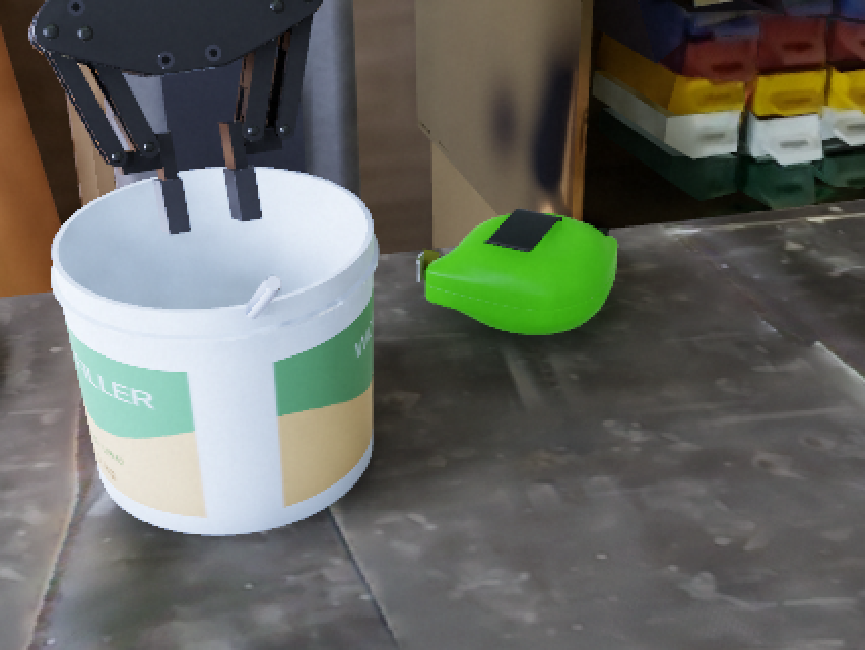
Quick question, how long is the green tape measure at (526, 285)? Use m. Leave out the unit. 0.082
